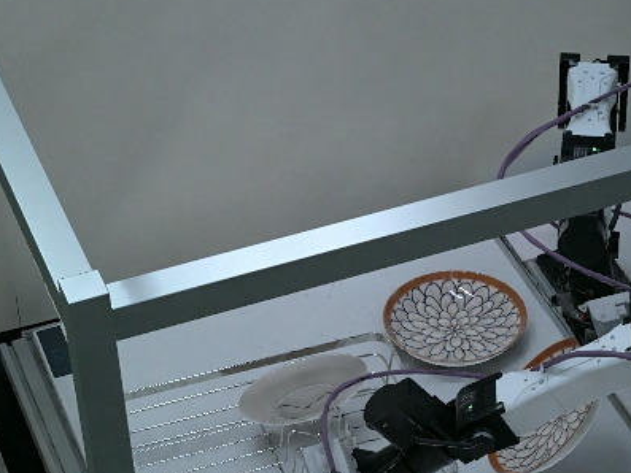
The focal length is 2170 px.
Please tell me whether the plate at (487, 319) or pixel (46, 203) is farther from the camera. The plate at (487, 319)
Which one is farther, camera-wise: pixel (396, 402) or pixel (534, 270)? Pixel (534, 270)
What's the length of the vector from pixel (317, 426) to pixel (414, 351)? 0.2m
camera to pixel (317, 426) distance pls 3.0m
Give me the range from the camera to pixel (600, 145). 2.6m
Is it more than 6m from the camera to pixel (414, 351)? No
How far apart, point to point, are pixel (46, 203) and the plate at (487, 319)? 1.6m
